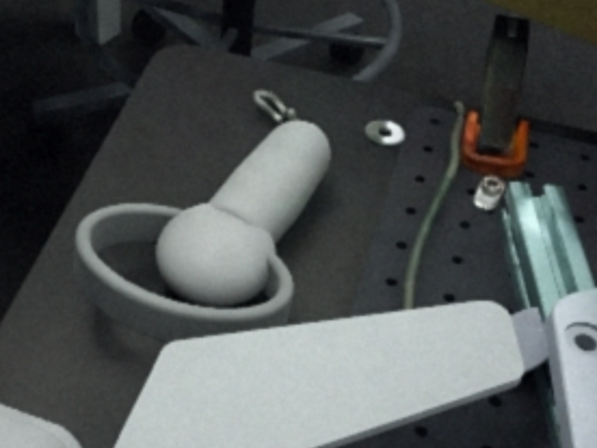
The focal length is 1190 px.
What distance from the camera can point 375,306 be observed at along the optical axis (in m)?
0.513

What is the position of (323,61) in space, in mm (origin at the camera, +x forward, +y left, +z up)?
(2216, -47, 304)

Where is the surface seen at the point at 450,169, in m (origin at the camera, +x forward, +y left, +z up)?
(0.579, -0.073, 0.026)

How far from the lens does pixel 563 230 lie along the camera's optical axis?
0.527m

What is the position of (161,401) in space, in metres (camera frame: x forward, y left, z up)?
(0.395, 0.046, -0.058)

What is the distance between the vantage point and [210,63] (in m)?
0.658

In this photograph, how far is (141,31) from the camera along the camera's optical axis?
7.141 feet

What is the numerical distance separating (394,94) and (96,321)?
0.237 meters

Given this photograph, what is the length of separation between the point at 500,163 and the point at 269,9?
1793 mm

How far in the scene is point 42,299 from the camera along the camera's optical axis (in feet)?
1.663

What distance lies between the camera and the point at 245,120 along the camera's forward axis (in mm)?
622

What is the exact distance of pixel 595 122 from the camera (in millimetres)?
2153

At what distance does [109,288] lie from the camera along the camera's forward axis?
1.448ft

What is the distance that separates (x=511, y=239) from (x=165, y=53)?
230mm

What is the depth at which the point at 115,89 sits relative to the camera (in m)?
1.908
